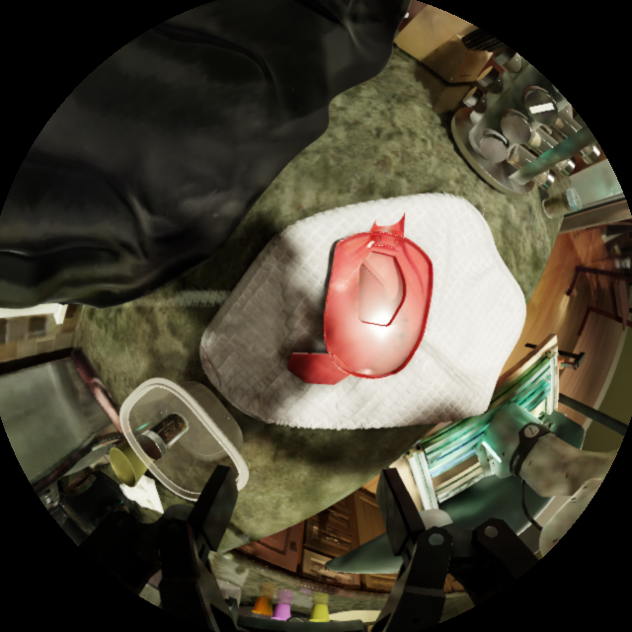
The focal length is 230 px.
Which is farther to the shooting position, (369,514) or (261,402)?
(369,514)

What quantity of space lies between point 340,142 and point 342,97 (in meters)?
0.12

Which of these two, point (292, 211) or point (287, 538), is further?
point (287, 538)

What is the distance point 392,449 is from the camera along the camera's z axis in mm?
300

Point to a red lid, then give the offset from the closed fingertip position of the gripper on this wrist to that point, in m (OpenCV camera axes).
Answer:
[365,290], offset (0.063, -0.106, 0.178)

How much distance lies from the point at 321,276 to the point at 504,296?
0.954ft

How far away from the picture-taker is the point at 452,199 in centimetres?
22.8

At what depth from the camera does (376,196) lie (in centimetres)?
27.4

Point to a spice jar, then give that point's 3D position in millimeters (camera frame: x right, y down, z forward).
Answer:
(168, 427), at (-217, 163, 259)

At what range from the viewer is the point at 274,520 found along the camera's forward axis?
322 mm

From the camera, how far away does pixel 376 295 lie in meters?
0.27

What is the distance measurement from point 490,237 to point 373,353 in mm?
235

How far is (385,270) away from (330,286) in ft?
0.23

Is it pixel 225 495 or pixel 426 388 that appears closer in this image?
pixel 225 495

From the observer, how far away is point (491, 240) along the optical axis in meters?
0.24

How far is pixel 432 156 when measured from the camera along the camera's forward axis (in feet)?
0.87

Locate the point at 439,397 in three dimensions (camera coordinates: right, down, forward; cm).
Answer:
(16.5, 10.9, 26.1)

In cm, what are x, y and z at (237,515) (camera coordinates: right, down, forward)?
(-16.3, 41.4, 32.5)

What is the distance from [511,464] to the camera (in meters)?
0.27
